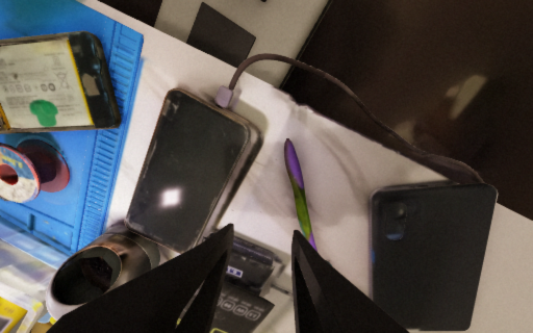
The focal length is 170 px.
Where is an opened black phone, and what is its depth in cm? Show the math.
Pixel: (53, 104)
Endpoints: (56, 33), (61, 130)
Span in pixels = √((61 − 56)² + (130 − 33)²) = 97 px
Real span ≈ 7.9 cm
Distance = focal length × real span ÷ span in pixels = 170 × 7.9 ÷ 97 = 13.8 cm
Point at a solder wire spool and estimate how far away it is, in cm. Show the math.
Pixel: (35, 164)
Endpoints: (34, 139), (34, 198)
Span in pixels = 198 − 139 = 59 px
Real span ≈ 5.8 cm
Distance = focal length × real span ÷ span in pixels = 170 × 5.8 ÷ 59 = 16.7 cm
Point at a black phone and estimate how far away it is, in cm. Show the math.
Pixel: (186, 191)
Endpoints: (145, 154), (222, 192)
Span in pixels = √((222 − 145)² + (192 − 154)²) = 86 px
Real span ≈ 7.6 cm
Distance = focal length × real span ÷ span in pixels = 170 × 7.6 ÷ 86 = 15.0 cm
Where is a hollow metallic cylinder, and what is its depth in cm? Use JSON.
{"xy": [71, 293], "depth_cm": 16.7}
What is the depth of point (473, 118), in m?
0.762
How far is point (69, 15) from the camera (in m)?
0.139
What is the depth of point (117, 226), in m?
0.197
